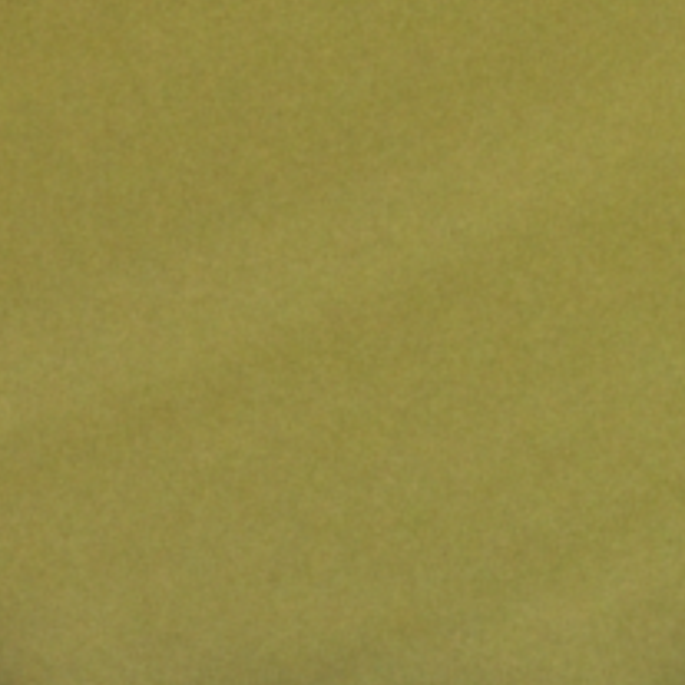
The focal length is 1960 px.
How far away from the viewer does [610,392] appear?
0.368ft

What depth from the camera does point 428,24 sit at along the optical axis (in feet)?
0.42

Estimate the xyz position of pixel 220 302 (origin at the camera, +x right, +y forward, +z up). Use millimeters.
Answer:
(-7, 117, 2)

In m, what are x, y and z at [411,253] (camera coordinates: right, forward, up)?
(0.004, 0.119, 0.005)

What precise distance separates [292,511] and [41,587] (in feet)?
0.05

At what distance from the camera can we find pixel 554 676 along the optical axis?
0.334ft

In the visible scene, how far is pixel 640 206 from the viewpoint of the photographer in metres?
0.12

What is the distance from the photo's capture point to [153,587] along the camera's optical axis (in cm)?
10.6

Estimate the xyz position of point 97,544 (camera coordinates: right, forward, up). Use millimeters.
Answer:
(-13, 108, -11)

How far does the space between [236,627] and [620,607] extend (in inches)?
0.81

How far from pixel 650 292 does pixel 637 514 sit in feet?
0.05

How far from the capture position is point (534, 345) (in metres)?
0.11

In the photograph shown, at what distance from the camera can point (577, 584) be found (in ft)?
0.34

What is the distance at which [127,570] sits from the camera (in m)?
0.11

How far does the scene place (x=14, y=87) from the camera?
0.13 m
